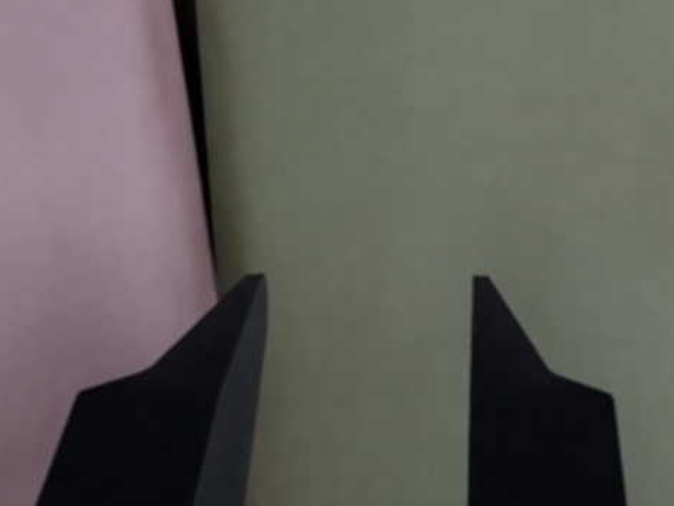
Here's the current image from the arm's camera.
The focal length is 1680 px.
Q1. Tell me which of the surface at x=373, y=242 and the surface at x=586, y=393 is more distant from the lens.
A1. surface at x=373, y=242

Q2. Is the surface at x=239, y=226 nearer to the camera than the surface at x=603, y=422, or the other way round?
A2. surface at x=603, y=422

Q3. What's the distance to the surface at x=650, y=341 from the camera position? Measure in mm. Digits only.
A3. 255

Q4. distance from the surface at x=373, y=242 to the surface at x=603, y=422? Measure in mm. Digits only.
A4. 117

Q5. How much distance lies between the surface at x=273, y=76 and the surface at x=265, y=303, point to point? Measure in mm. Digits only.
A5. 81

